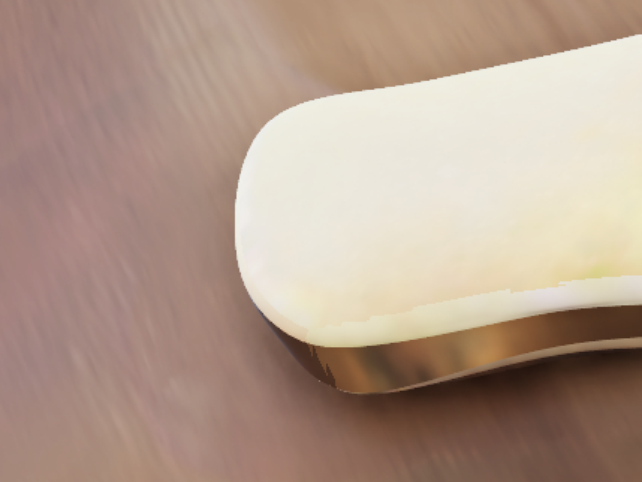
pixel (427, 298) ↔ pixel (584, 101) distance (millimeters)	39
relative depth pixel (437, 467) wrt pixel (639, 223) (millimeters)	25
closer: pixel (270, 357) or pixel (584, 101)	pixel (584, 101)
